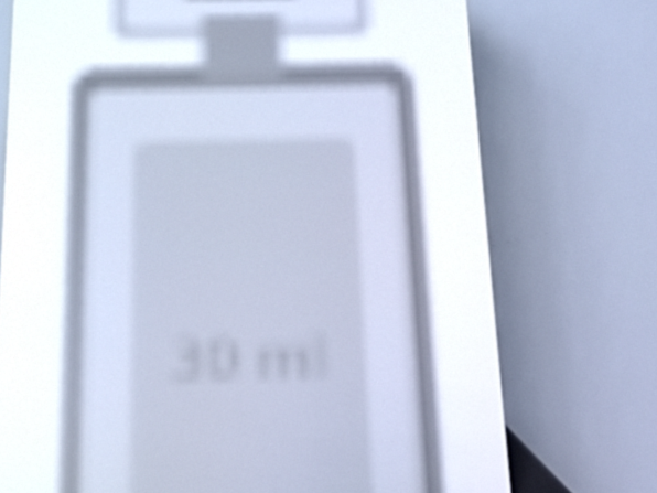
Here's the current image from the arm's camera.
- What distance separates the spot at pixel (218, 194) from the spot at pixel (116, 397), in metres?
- roughly 0.019 meters
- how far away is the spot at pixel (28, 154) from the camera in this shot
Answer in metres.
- It's roughly 0.091 meters from the lens.
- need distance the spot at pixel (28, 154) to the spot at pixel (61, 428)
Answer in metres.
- Roughly 0.024 meters in a straight line.
